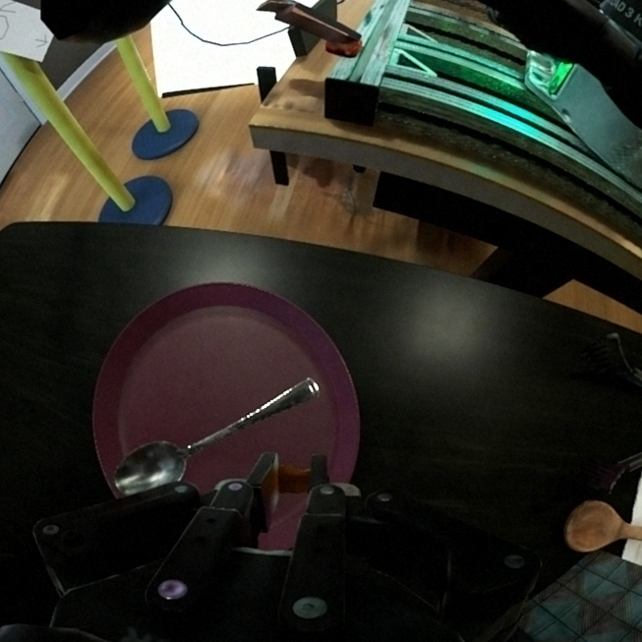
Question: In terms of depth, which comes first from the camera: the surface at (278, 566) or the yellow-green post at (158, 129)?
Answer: surface at (278, 566)

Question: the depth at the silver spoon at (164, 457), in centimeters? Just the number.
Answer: 19.6

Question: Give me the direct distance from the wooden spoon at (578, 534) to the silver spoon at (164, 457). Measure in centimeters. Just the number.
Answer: 33.7

